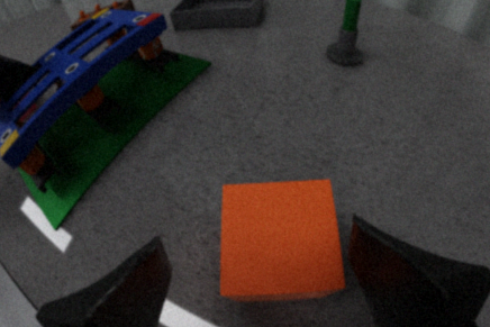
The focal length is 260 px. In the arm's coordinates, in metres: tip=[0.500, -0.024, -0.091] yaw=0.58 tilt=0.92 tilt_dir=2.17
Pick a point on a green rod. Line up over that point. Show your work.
Green rod: at (352, 11)
Where the gripper would land: (260, 243)
Error right in the picture ≈ 0.113 m
Error up in the picture ≈ 0.225 m
Picture right, in the arm's axes = (cos(yaw), sin(yaw)) = (cos(0.58), sin(0.58)) = (0.836, 0.548)
Picture up, in the arm's axes = (-sin(yaw), cos(yaw)) = (-0.548, 0.836)
Move = error right × picture right + error up × picture up = 0.113 × (0.836, 0.548) + 0.225 × (-0.548, 0.836) = (-0.029, 0.250) m
Target = tip + move = (0.500, -0.024) + (-0.029, 0.250) = (0.471, 0.226) m
Distance to move = √((-0.029)² + 0.250²) = 0.252 m
Lined up to begin with (within 0.02 m)? 0.252 ≥ 0.02, so no
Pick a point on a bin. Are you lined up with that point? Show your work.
Bin: at (236, 3)
Where the gripper would land: (260, 243)
Error right in the picture ≈ -0.016 m
Error up in the picture ≈ 0.410 m
Picture right, in the arm's axes = (cos(yaw), sin(yaw)) = (cos(0.58), sin(0.58)) = (0.836, 0.548)
Picture up, in the arm's axes = (-sin(yaw), cos(yaw)) = (-0.548, 0.836)
Move = error right × picture right + error up × picture up = -0.016 × (0.836, 0.548) + 0.410 × (-0.548, 0.836) = (-0.238, 0.334) m
Target = tip + move = (0.500, -0.024) + (-0.238, 0.334) = (0.262, 0.310) m
Distance to move = √((-0.238)² + 0.334²) = 0.410 m
Lined up (within 0.02 m)? 0.410 ≥ 0.02, so no
